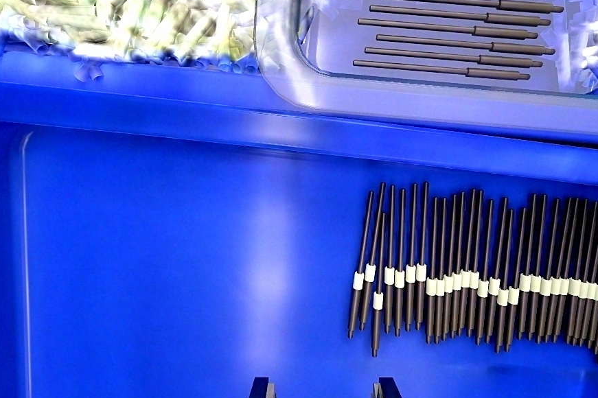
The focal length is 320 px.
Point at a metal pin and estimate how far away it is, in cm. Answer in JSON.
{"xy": [506, 60], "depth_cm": 15.8}
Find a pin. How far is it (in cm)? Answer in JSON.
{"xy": [463, 285], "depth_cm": 18.4}
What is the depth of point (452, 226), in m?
0.179
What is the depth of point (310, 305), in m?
0.193
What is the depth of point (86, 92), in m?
0.132
